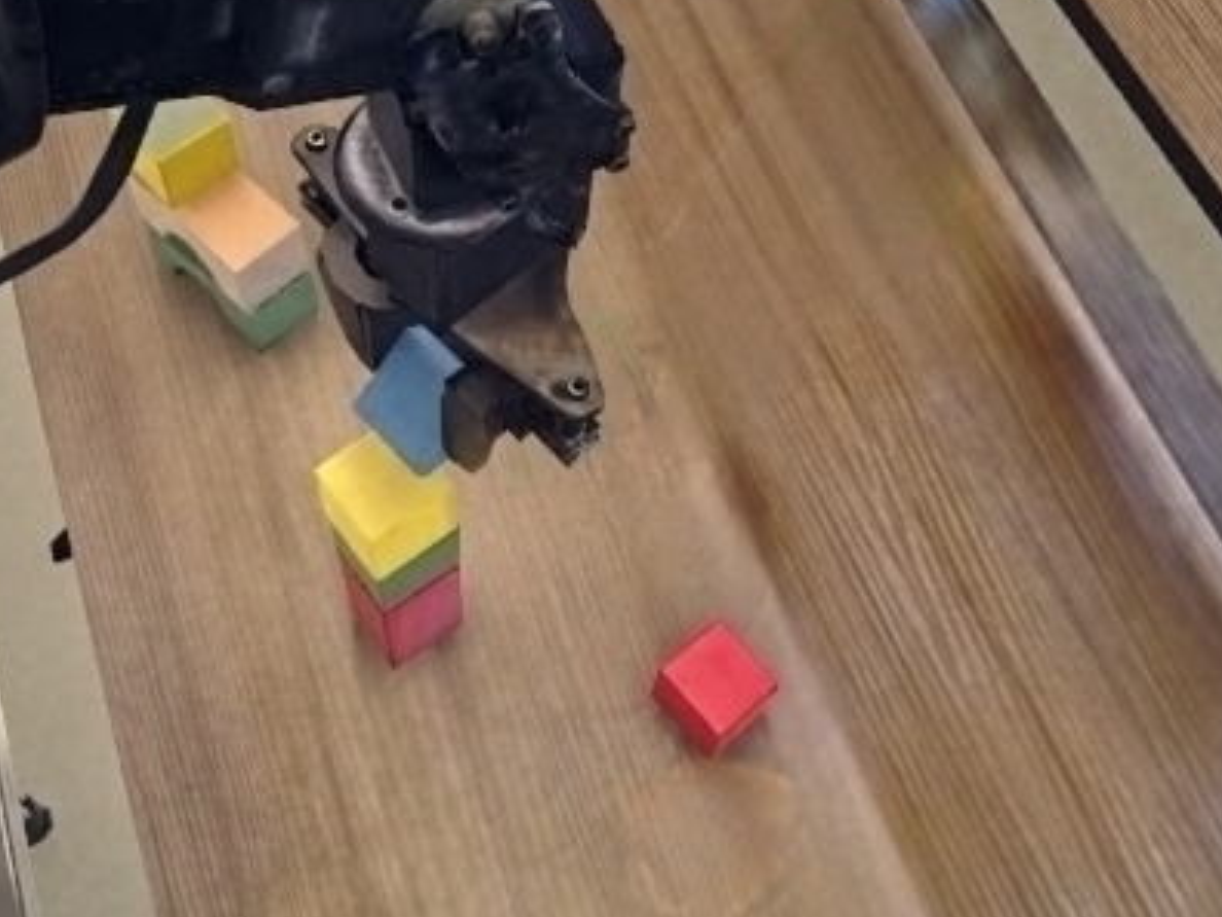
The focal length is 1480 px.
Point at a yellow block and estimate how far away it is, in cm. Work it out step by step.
Position in the image: (387, 526)
Edge pixels: (350, 444), (423, 549)
Size in the image = sqrt((423 - 350)^2 + (549 - 444)^2) = 128 px
True size: about 3.9 cm
Depth = focal length * true size / size in the image = 1480 * 3.9 / 128 = 45.1 cm
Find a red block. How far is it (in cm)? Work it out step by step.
Position in the image: (408, 631)
Edge pixels: (352, 606), (462, 620)
Size in the image = sqrt((462 - 352)^2 + (620 - 606)^2) = 111 px
True size: about 3.9 cm
Depth = focal length * true size / size in the image = 1480 * 3.9 / 111 = 52.0 cm
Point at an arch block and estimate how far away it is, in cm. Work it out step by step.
Position in the image: (251, 257)
Edge pixels: (191, 248), (253, 182)
Size in the image = sqrt((253 - 191)^2 + (248 - 182)^2) = 91 px
True size: about 3.2 cm
Depth = focal length * true size / size in the image = 1480 * 3.2 / 91 = 52.0 cm
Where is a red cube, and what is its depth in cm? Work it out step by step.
Position in the image: (723, 696)
Edge pixels: (676, 722), (752, 651)
Size in the image = sqrt((752 - 676)^2 + (722 - 651)^2) = 104 px
True size: about 3.7 cm
Depth = focal length * true size / size in the image = 1480 * 3.7 / 104 = 52.7 cm
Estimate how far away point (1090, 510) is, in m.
0.573
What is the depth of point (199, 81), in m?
0.239
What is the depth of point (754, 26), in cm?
67.7
